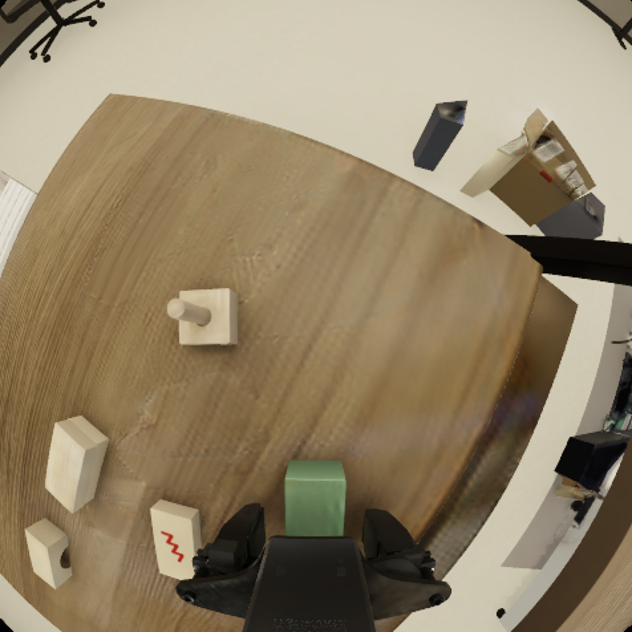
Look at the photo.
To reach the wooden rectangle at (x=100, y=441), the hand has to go left.
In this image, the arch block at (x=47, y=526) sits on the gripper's left.
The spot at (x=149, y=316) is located 15.7 centimetres from the end effector's fingertips.
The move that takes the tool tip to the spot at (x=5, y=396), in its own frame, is 27.7 centimetres to the left, 4.3 centimetres up and 2.0 centimetres forward.
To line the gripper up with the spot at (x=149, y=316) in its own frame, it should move 10.4 centimetres to the left and 11.6 centimetres up.
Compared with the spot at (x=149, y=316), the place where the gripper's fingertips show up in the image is lower.
